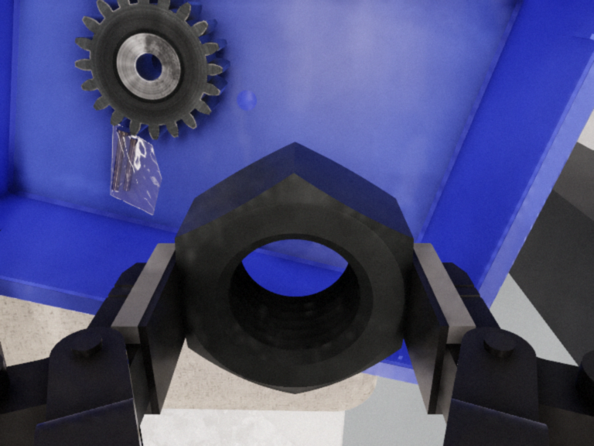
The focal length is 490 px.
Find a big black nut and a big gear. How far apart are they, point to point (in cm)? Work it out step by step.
Big black nut: at (293, 173), depth ≈ 10.6 cm
Big gear: at (163, 108), depth ≈ 17.3 cm
Gap across the image ≈ 5.5 cm
Depth gap = 17.3 - 10.6 = 6.7 cm
Straight-line distance = √(gap across the image² + depth gap²) = √(5.5² + 6.7²) = 8.7 cm
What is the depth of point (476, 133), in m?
0.192
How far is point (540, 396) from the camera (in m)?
0.081
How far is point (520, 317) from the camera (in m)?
1.169
